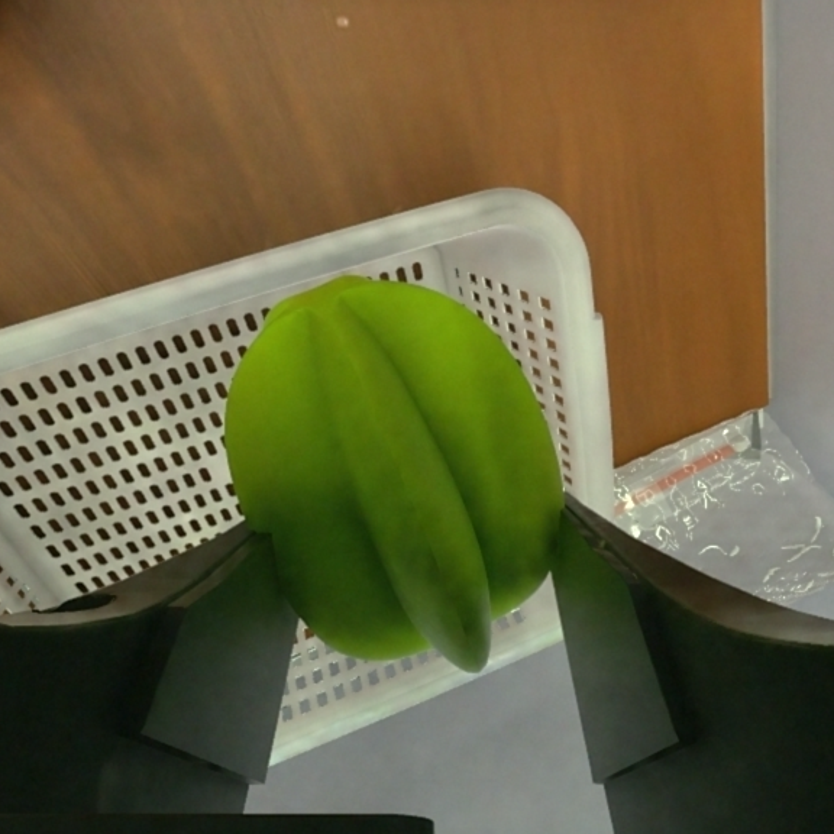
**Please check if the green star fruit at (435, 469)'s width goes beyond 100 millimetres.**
No

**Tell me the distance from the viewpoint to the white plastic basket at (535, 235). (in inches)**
Around 8.9 inches.

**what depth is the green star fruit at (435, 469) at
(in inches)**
Close to 4.1 inches.

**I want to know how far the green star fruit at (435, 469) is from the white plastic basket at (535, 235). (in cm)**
15.2 centimetres

